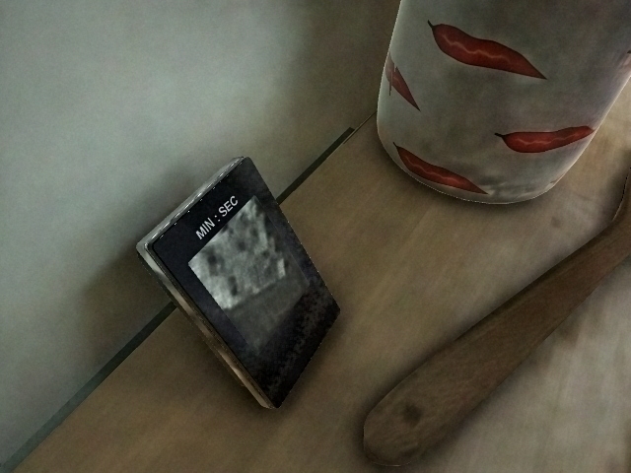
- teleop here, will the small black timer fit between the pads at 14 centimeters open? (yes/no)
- yes
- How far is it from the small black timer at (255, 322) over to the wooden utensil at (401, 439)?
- 7.6 centimeters
